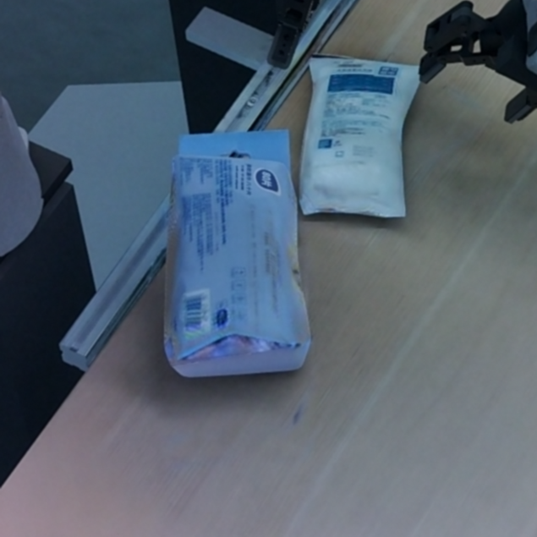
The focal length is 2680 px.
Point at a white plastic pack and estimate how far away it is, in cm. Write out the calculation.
Position in the image: (364, 168)
Edges: (304, 133), (400, 141)
Span in pixels = sqrt((400 - 304)**2 + (141 - 133)**2) = 96 px
True span ~ 9.2 cm
Distance = focal length * true span / span in pixels = 2680 * 9.2 / 96 = 256.8 cm
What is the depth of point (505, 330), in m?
2.413
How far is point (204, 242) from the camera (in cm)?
235.3
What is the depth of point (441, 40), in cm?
237.3
